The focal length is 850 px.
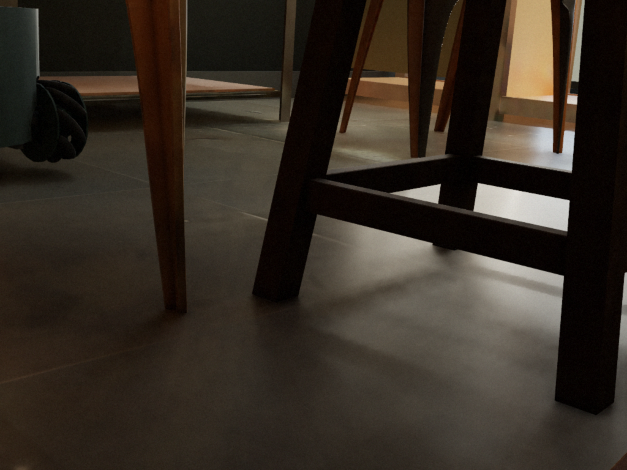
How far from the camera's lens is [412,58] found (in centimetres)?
184.7

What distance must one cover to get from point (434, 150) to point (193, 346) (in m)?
1.39

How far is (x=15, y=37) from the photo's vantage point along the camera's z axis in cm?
129.2

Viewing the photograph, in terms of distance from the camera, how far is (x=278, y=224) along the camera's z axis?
84.5 cm

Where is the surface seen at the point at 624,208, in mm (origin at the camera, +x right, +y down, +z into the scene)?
(237, -20, 644)

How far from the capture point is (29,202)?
3.999ft

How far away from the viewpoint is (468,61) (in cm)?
101.5

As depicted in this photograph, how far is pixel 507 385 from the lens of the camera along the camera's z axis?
0.69m

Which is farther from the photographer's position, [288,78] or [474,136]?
[288,78]

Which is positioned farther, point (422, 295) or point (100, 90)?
point (100, 90)

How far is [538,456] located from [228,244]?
1.874 feet

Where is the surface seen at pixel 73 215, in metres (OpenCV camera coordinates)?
(-0.331, -0.027, 1.163)

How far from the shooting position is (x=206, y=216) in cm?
120.1

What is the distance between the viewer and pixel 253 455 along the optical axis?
1.802 ft

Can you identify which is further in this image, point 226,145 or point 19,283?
point 226,145

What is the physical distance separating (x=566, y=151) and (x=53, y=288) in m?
1.61

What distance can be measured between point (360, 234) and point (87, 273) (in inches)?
15.74
